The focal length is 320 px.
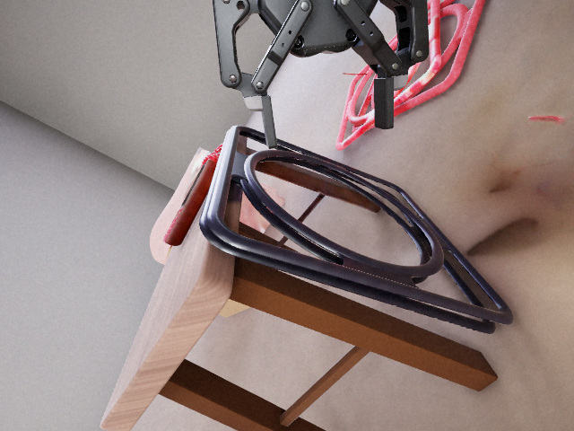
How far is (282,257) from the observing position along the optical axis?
0.816 ft

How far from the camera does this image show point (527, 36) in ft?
1.644

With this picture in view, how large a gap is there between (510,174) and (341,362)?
31.7cm

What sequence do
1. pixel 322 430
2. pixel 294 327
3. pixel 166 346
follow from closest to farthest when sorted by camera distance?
pixel 166 346, pixel 322 430, pixel 294 327

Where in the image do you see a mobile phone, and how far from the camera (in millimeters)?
[186, 211], 405 millimeters

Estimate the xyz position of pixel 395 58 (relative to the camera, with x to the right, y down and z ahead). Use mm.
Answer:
(77, -112, 231)

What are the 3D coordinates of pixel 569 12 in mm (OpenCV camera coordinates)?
(396, -285, 454)

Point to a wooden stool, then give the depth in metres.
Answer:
(190,283), 0.236 metres

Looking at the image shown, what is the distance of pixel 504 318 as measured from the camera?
12.14 inches

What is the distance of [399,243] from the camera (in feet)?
1.735

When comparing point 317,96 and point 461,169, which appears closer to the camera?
point 461,169

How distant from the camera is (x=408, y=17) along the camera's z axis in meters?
0.227

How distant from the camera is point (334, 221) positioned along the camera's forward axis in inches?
29.80

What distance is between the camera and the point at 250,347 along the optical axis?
2.693 ft

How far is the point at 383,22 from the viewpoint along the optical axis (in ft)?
3.773

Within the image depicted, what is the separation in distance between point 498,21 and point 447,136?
239mm

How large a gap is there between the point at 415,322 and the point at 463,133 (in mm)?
312

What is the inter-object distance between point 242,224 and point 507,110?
1.485ft

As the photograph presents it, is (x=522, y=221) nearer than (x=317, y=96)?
Yes
